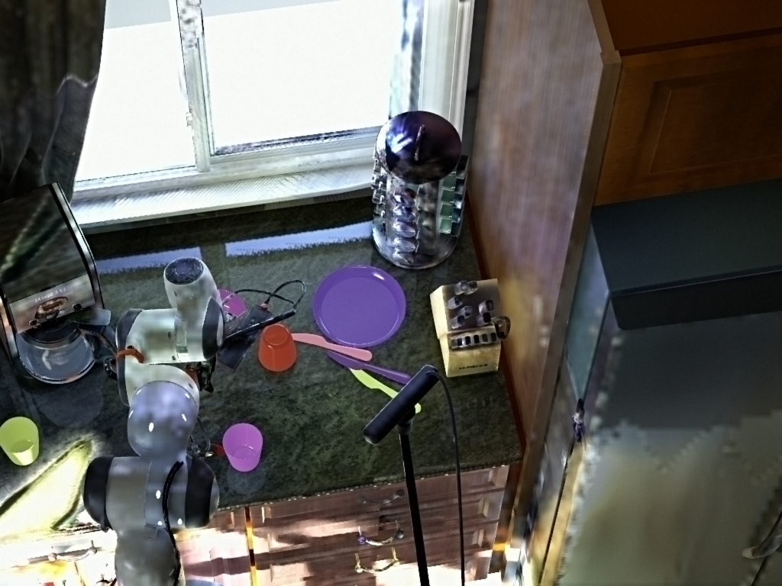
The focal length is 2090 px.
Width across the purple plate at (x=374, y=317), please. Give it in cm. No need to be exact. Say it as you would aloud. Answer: Eighteen centimetres
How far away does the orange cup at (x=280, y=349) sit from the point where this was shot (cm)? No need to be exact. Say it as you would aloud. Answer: Four hundred six centimetres
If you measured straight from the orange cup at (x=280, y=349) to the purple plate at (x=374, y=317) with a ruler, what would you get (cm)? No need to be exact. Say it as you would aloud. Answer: Twenty-three centimetres
